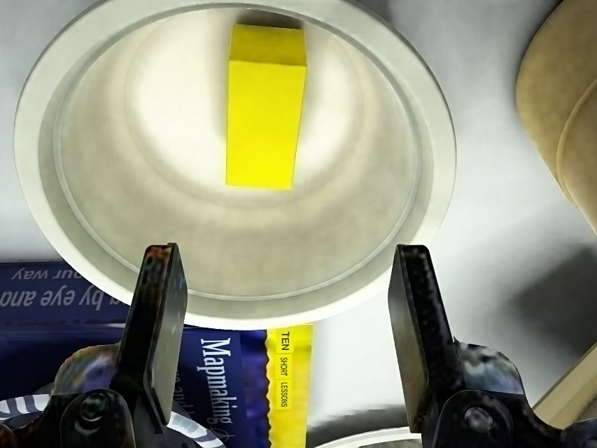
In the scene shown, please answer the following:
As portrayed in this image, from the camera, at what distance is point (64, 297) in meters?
0.281

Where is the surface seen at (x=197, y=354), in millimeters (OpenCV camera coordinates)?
(-53, 69, 288)

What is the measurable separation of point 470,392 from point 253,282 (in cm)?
16.3

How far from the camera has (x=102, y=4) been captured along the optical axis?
149 millimetres

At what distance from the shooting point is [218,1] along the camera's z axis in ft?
0.489

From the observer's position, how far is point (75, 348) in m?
0.281

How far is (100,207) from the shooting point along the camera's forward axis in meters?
0.224

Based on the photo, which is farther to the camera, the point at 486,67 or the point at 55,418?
the point at 486,67

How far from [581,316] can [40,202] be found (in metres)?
0.323

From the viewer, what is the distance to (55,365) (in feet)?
0.952

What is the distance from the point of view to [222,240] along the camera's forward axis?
0.866 ft

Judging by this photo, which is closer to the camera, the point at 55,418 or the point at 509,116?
the point at 55,418

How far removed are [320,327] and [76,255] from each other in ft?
0.589

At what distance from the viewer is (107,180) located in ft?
0.755

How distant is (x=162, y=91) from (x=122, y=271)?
0.257 ft

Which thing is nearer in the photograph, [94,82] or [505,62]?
[94,82]

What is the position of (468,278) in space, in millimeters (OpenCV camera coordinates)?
(100, 32, 324)

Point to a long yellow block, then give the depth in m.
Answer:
[263, 113], 0.205 m
